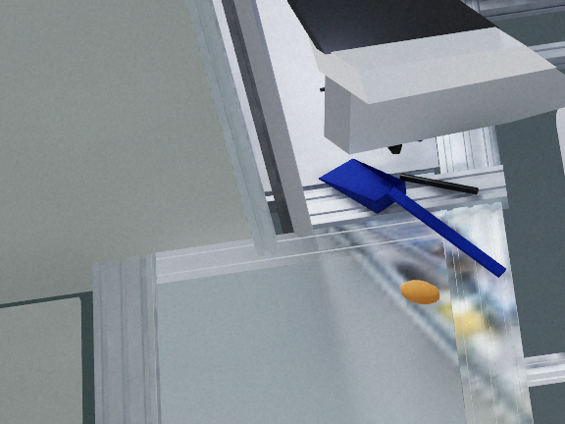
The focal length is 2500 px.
The distance between the lens and the spot at pixel (396,183) is 3.6m.
Seen from the camera, the black pen at pixel (447,185) lies at a depth of 3.6m.
From the viewpoint of this photo, the spot at pixel (273,56) is 3.8m away.
The distance from the camera to the blue dustpan at pixel (360,184) is 3.7m.
The camera sees the spot at pixel (267,15) at a depth of 3.9m.
The distance of the spot at pixel (302,143) from the spot at pixel (267,15) is about 0.3m.
The spot at pixel (285,55) sits 3.8m from the camera.
